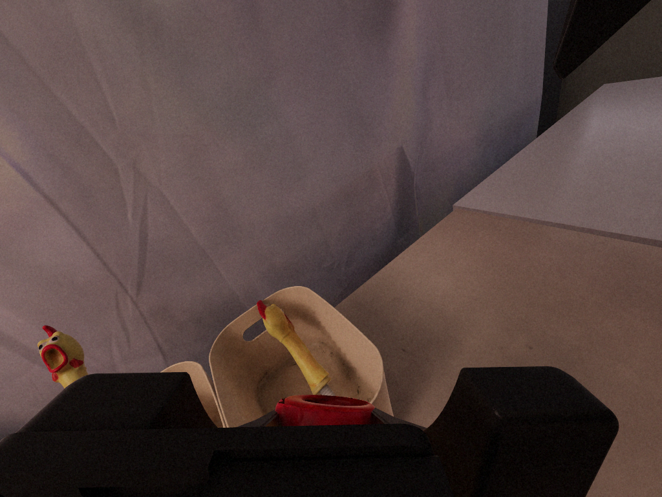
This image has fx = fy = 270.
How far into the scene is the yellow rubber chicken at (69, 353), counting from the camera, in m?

0.343 meters

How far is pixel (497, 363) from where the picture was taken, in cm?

39.6 centimeters

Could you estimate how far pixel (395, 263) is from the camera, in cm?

64.5 centimeters

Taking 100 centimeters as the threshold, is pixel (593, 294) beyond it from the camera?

no

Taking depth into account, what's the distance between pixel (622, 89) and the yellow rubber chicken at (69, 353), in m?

1.914 meters

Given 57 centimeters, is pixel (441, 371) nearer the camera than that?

yes

